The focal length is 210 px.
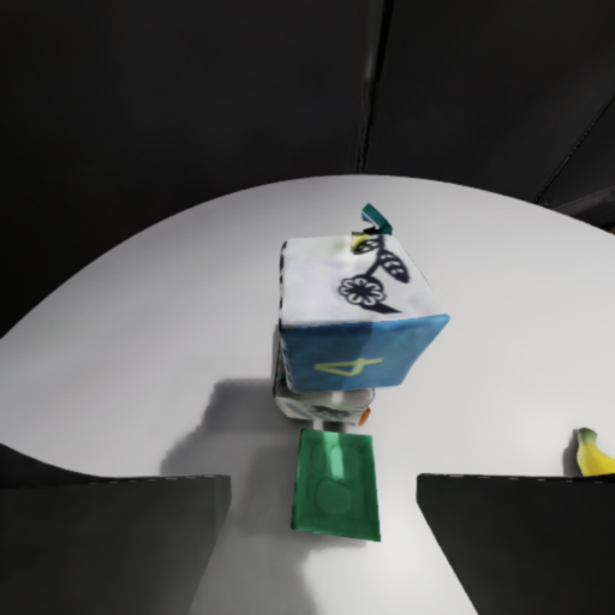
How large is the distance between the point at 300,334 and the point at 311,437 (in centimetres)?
10.7

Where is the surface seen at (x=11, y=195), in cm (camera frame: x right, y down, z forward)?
(-74.4, -28.2, 53.4)

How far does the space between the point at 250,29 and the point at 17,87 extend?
505mm

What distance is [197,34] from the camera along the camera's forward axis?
47.2 centimetres

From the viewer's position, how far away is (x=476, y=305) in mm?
290

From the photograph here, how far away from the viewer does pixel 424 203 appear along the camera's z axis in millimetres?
475

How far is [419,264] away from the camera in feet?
1.15

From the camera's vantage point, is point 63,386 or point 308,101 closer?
point 63,386

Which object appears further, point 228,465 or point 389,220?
point 389,220

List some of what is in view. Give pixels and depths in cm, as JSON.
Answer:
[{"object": "green block", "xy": [344, 502], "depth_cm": 13.6}]

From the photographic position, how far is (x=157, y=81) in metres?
0.50

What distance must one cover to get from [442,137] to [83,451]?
1.28m

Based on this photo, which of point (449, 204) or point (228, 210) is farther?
point (228, 210)

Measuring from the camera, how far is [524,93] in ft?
2.81

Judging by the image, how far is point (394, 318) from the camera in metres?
0.10

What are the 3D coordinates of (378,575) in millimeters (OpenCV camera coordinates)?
(50, 189, 150)

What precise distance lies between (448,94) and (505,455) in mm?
1070

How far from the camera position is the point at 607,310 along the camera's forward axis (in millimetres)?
270
